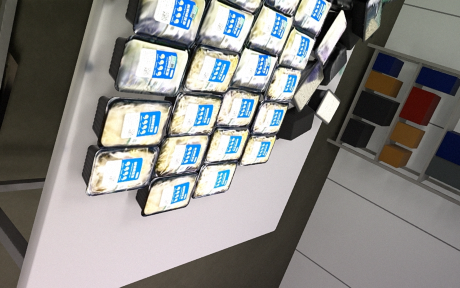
How far back from the lens is the sprout pack at x=125, y=170?
(A) 451 millimeters
(B) 1820 millimeters
(C) 906 millimeters
=> (C) 906 millimeters
Figure out the length of the sprout pack at x=125, y=170.
(A) 173 millimeters
(B) 121 millimeters
(C) 246 millimeters
=> (A) 173 millimeters
